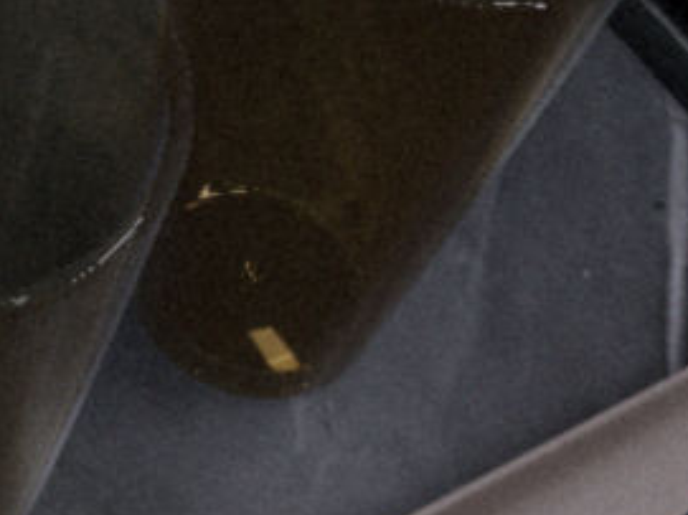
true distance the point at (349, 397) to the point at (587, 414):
6.0 cm
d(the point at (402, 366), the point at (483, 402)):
2.1 cm
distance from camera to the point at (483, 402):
37.7 cm
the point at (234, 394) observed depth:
35.9 cm
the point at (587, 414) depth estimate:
38.4 cm
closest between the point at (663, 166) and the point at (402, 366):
the point at (402, 366)
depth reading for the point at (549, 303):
40.1 cm
